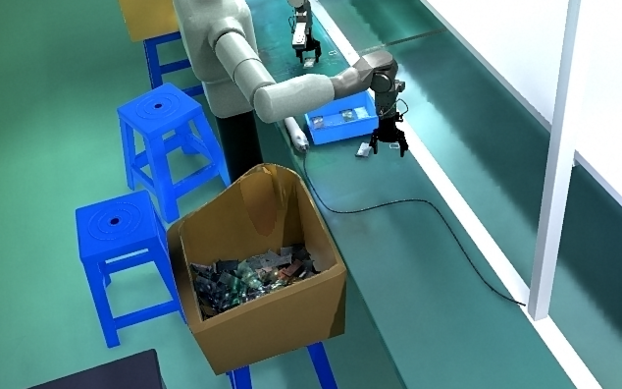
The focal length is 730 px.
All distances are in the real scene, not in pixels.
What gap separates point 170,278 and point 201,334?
0.79m

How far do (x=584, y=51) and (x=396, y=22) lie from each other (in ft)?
5.54

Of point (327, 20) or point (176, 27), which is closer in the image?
point (327, 20)

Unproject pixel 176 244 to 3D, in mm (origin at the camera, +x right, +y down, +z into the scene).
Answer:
(-399, 147, 2160)

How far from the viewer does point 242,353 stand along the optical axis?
203.6 centimetres

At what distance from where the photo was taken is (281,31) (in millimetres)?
2914

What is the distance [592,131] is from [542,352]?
54.4cm

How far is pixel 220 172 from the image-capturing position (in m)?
3.32

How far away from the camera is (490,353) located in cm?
169.1

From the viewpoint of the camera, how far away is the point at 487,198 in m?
2.08

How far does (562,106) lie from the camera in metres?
1.33

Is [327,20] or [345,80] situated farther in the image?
[327,20]

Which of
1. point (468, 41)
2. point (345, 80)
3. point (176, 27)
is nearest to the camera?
point (468, 41)

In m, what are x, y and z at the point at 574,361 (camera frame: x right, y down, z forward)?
(0.591, 0.375, 1.639)

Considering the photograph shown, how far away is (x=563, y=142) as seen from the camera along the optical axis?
4.514ft

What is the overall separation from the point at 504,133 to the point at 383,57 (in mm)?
619

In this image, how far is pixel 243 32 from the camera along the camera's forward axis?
6.649ft
